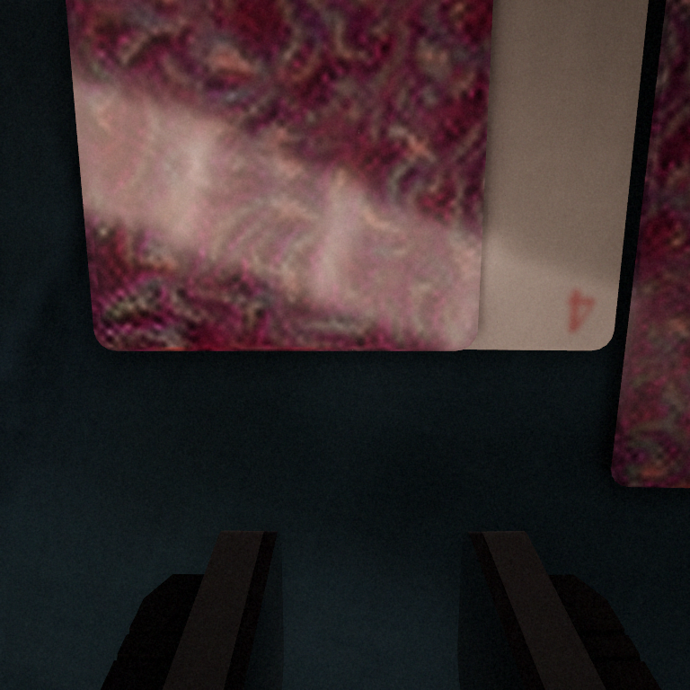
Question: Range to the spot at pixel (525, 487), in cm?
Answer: Around 13.0 centimetres.

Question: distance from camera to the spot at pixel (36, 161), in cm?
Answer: Estimated at 11.6 centimetres.

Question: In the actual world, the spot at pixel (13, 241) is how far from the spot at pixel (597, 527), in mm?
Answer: That's roughly 102 millimetres.

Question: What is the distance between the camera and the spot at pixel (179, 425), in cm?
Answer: 12.6 centimetres, roughly.

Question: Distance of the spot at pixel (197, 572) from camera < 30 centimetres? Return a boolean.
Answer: true

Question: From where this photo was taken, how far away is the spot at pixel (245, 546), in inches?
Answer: Close to 3.5 inches.

